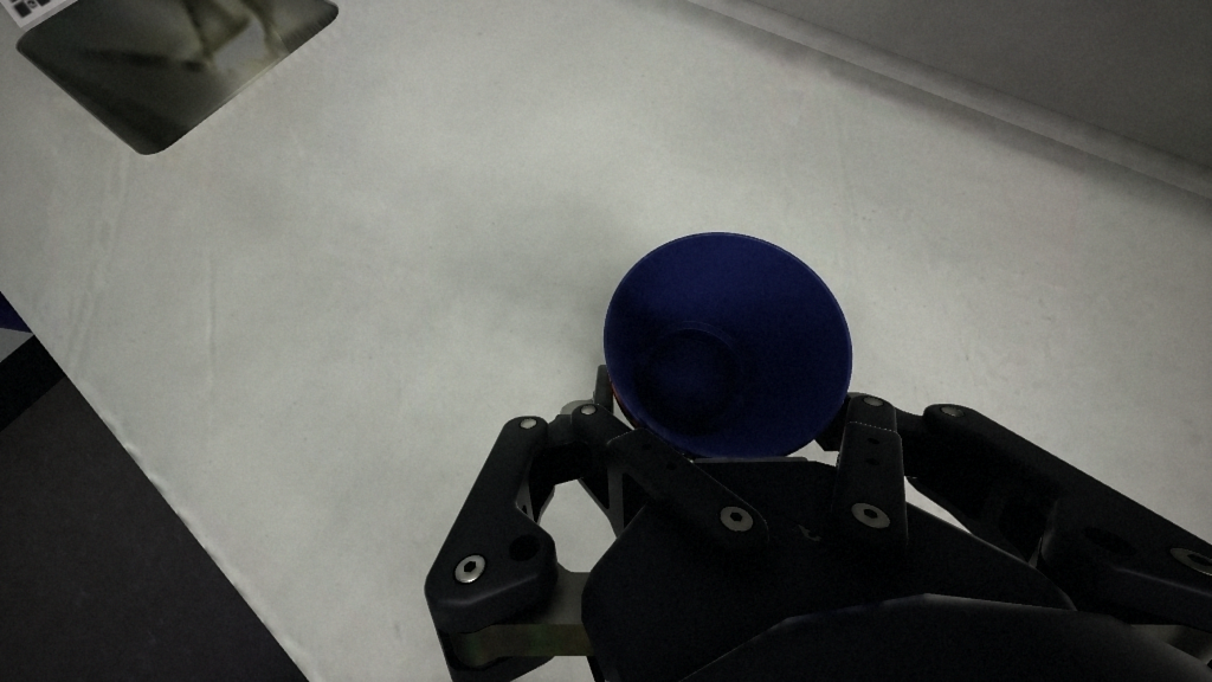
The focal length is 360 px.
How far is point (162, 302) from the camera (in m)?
0.292
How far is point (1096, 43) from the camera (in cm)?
24.6
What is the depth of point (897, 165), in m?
0.289
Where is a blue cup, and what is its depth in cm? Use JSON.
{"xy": [741, 332], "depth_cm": 16.8}
